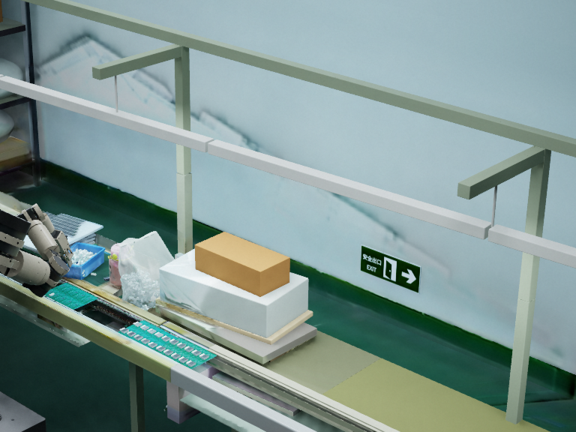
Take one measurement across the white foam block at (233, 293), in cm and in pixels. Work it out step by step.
Physical span ≈ 54.6 cm
Endpoints: (159, 276), (305, 311)
Apparent span = √((305 − 159)² + (311 − 276)²) = 150 px
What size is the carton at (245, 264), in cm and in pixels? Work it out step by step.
Physical span ≈ 36.3 cm
Endpoints: (195, 245), (288, 282)
Apparent span = √((288 − 195)² + (282 − 245)²) = 100 px
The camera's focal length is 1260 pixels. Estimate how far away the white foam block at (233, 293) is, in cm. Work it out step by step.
Depth = focal length × physical span / apparent span = 1260 × 54.6 / 150 = 458.6 cm
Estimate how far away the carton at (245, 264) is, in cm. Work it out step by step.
Depth = focal length × physical span / apparent span = 1260 × 36.3 / 100 = 457.4 cm
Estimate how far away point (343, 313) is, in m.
6.17
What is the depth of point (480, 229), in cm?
357.6
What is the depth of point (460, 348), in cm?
582.9
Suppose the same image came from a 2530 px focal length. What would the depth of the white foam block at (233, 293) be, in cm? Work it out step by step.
Depth = focal length × physical span / apparent span = 2530 × 54.6 / 150 = 920.9 cm
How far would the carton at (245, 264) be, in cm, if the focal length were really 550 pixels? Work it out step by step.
Depth = focal length × physical span / apparent span = 550 × 36.3 / 100 = 199.7 cm
